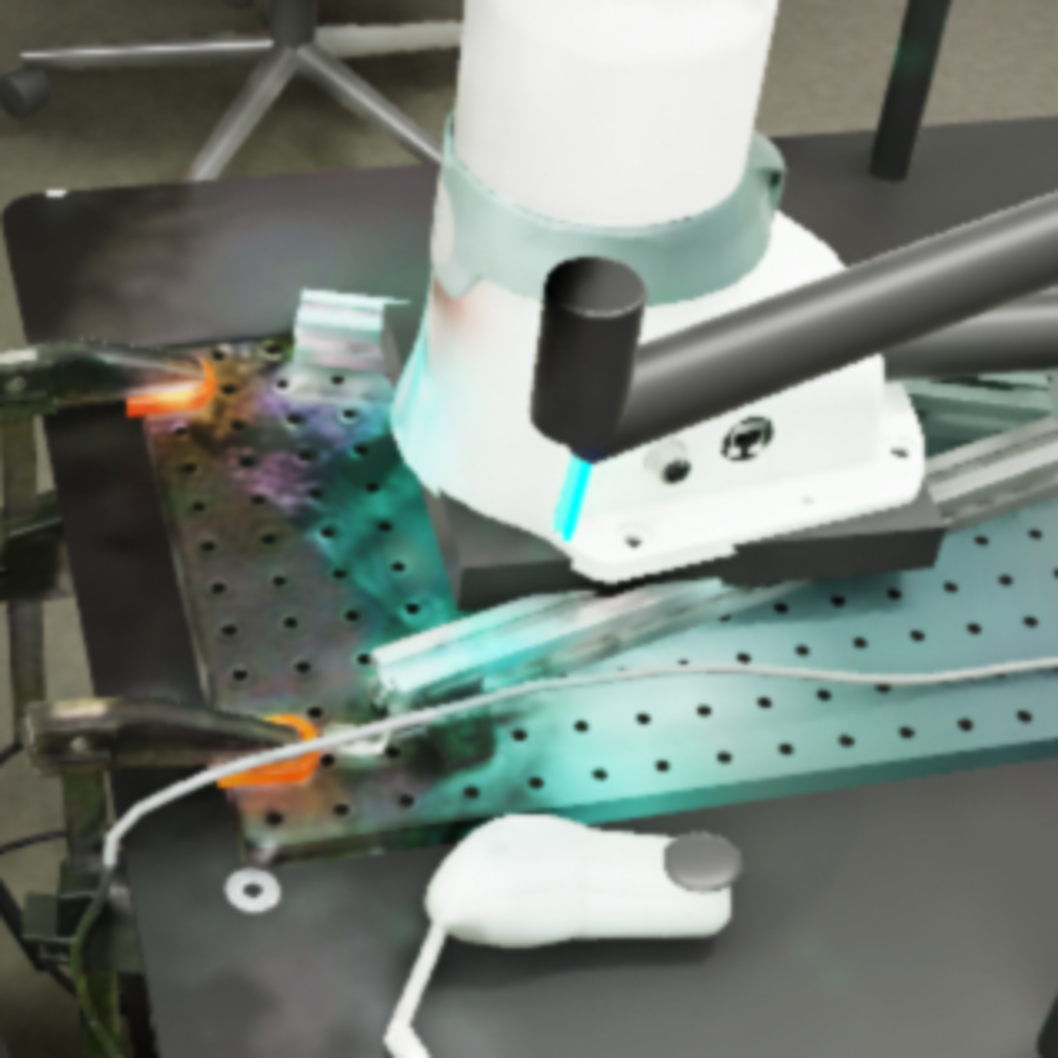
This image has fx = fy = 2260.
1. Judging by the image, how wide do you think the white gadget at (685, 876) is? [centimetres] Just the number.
4.2
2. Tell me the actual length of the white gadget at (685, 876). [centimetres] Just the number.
10.9
